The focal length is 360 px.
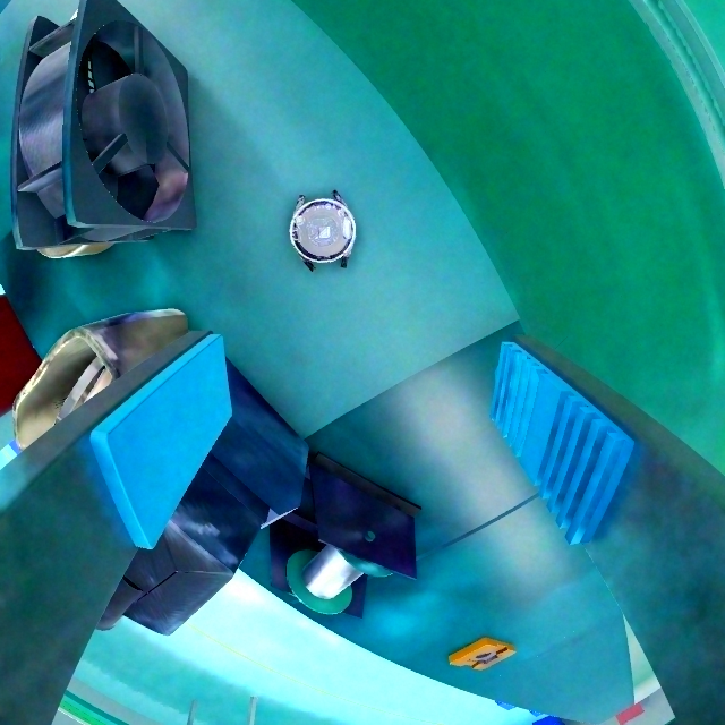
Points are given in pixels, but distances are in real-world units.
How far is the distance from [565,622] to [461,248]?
2.011 ft

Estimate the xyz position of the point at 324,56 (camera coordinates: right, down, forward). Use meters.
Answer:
(-0.026, -0.210, 0.180)

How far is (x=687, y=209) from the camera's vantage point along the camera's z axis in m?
0.221

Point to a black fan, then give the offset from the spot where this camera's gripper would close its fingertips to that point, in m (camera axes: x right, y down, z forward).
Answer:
[104,135], offset (-0.124, -0.113, 0.032)

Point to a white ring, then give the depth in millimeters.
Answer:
[78,389], 211 millimeters

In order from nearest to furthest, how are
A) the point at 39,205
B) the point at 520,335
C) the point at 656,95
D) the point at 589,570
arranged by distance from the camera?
the point at 520,335 < the point at 39,205 < the point at 656,95 < the point at 589,570

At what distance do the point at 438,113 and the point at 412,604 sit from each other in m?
0.484

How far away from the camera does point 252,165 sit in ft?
0.671

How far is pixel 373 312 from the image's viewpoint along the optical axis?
24.1 cm

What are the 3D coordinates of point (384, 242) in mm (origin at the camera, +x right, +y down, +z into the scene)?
(15, -79, 226)

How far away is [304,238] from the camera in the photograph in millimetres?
218

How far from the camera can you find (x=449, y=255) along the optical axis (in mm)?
230

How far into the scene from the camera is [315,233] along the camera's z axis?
0.710ft

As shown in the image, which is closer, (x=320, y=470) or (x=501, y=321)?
(x=501, y=321)

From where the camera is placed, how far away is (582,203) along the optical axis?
0.222 m

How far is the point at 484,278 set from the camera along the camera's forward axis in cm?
23.6

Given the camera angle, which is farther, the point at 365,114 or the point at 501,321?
the point at 501,321

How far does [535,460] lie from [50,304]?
13.71 inches

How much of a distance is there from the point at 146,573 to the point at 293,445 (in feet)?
0.473
